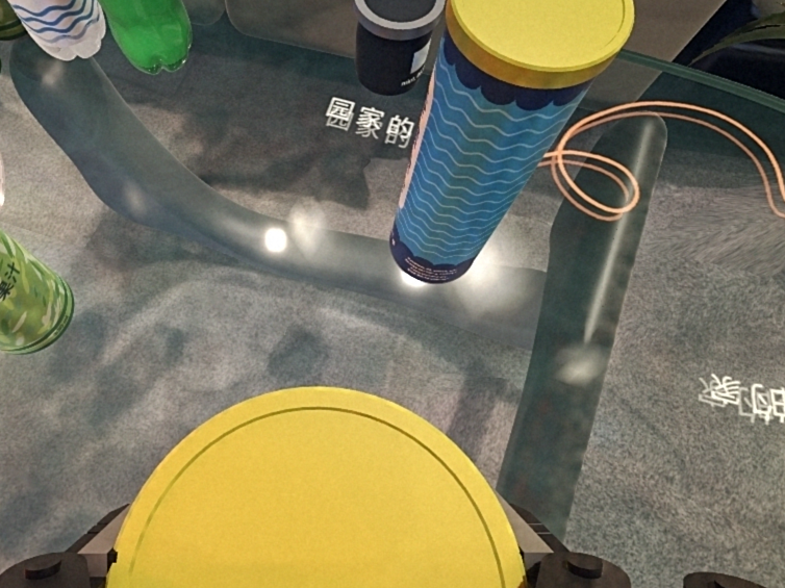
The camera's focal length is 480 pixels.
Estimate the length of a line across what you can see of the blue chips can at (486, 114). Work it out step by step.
Real size ~ 6.6 cm
Edges: (431, 77), (545, 155)
Apparent size = sqrt((545 - 431)**2 + (155 - 77)**2) = 138 px
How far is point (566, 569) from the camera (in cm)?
7.4
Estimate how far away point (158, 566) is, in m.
0.081
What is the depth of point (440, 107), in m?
0.222
